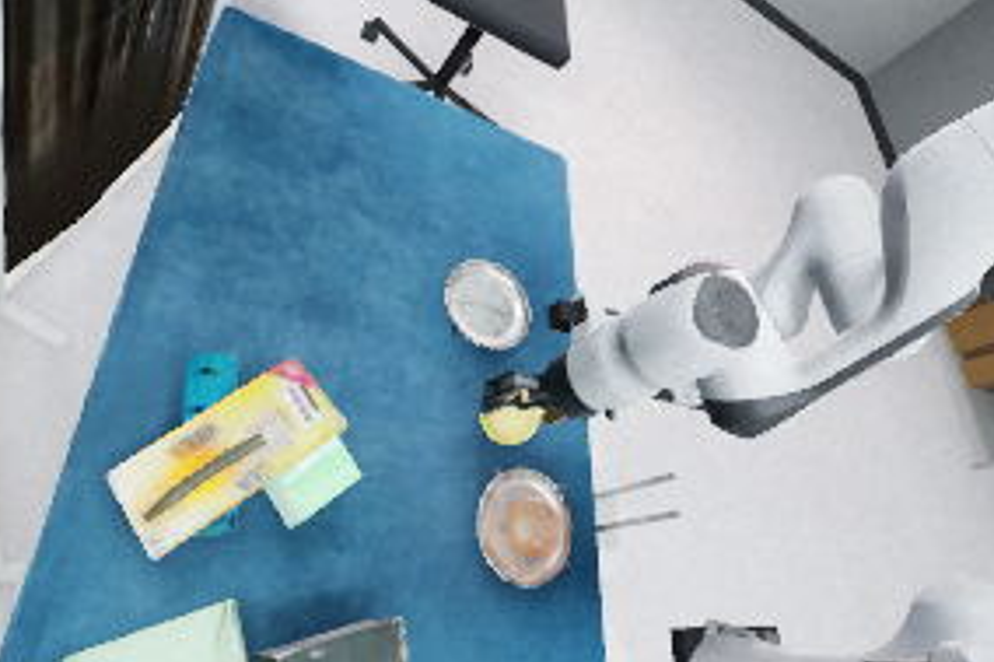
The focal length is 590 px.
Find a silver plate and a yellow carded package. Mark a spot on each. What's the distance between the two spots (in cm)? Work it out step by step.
Silver plate: pixel (477, 285), depth ≈ 85.8 cm
Yellow carded package: pixel (176, 502), depth ≈ 51.0 cm
Difference in the image plane ≈ 30.2 cm
Depth difference = 85.8 - 51.0 = 34.8 cm
Distance = sqrt(difference in the image plane^2 + depth difference^2) = sqrt(30.2^2 + 34.8^2) = 46.1 cm
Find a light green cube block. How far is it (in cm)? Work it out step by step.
Position in the image: (288, 492)
Edges: (277, 507), (349, 457)
Size in pixels = sqrt((349 - 277)^2 + (507 - 457)^2) = 88 px
True size ≈ 8.1 cm
Depth = focal length * true size / size in pixels = 590 * 8.1 / 88 = 54.3 cm
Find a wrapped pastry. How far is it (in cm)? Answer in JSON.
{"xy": [530, 523], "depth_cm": 70.5}
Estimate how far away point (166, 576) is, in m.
0.526
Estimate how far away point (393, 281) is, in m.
0.783
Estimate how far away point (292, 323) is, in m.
0.683
